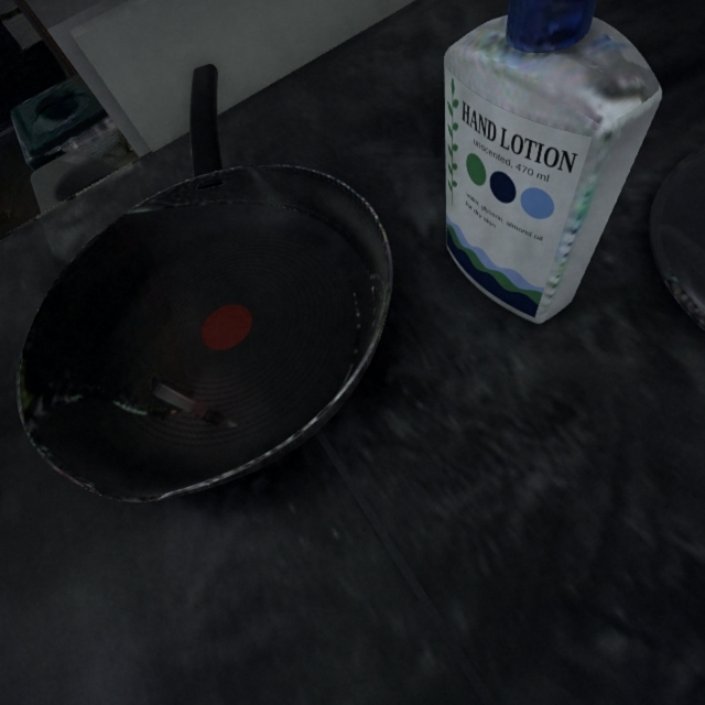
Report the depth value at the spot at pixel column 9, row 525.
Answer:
Depth: 27.4 centimeters.
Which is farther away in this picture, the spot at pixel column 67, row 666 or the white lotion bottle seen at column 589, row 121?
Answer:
The spot at pixel column 67, row 666, I'd say.
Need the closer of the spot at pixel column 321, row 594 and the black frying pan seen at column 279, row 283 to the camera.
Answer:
the spot at pixel column 321, row 594
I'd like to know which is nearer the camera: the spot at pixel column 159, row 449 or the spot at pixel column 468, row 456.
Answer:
Closer: the spot at pixel column 468, row 456
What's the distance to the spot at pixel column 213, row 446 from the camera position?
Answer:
Its depth is about 26.7 centimeters.
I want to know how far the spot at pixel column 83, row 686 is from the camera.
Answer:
That's 21.7 centimeters.
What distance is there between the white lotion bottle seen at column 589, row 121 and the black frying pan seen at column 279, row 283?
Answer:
Estimated: 23.1 centimeters.
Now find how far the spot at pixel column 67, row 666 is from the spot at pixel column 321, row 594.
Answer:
Roughly 14.8 centimeters in a straight line.
